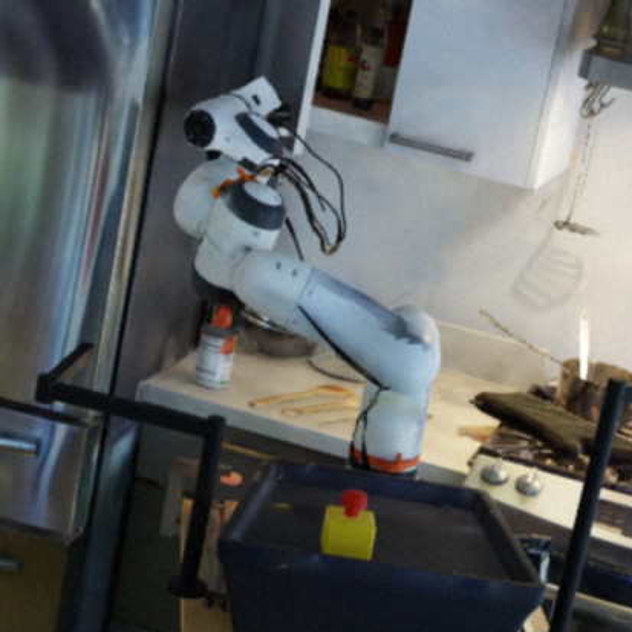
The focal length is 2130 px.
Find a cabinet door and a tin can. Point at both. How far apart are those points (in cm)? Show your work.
Cabinet door: pixel (481, 77), depth ≈ 420.4 cm
Tin can: pixel (215, 371), depth ≈ 423.4 cm
Gap across the image ≈ 78.5 cm
Depth gap = 423.4 − 420.4 = 3.0 cm
Total distance = √(gap across the image² + depth gap²) = √(78.5² + 3.0²) = 78.6 cm
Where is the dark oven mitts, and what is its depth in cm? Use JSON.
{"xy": [562, 426], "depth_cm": 418.0}
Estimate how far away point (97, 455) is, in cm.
410.8
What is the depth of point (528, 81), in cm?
418.0
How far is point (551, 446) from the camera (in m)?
4.12
